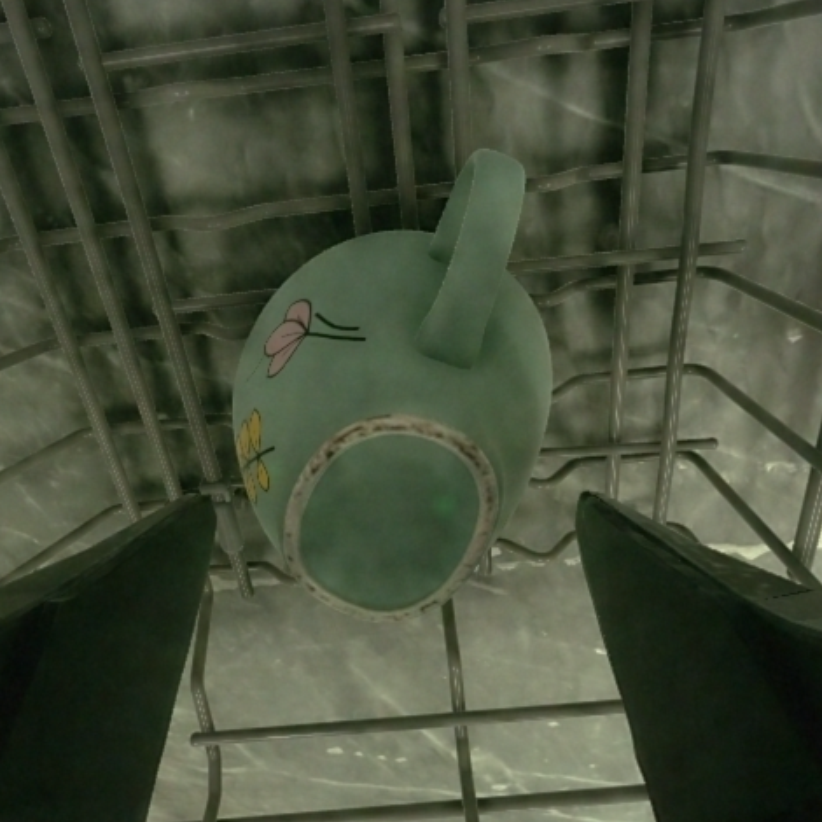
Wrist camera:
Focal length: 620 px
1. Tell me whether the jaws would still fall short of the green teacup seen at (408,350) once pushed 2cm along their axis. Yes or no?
No.
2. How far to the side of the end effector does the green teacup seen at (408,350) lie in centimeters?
0.3cm to the right.
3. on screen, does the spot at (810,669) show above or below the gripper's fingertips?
Below.
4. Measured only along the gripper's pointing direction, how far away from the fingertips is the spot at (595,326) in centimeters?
About 6.4cm.
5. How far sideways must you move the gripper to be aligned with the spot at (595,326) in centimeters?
6.2cm to the right.
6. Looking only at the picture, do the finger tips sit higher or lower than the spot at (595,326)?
Lower.
